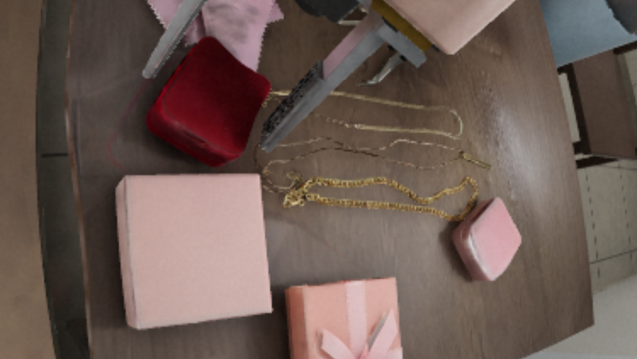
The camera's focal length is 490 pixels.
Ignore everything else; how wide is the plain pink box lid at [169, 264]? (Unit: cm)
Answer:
7.5 centimetres
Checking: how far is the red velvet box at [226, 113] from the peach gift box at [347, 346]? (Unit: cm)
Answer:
15.0 centimetres
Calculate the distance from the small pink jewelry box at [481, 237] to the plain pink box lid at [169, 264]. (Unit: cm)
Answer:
24.1 centimetres
